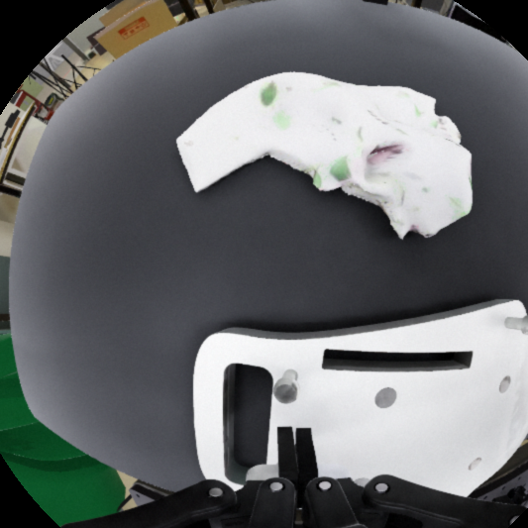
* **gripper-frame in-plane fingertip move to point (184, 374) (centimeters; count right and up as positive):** [-7.5, +1.9]
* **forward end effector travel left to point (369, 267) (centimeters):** 3.0
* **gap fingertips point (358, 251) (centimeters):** 11.5
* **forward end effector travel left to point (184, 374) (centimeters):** 4.6
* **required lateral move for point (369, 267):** right
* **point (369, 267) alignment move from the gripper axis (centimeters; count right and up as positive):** [+4.7, +9.3]
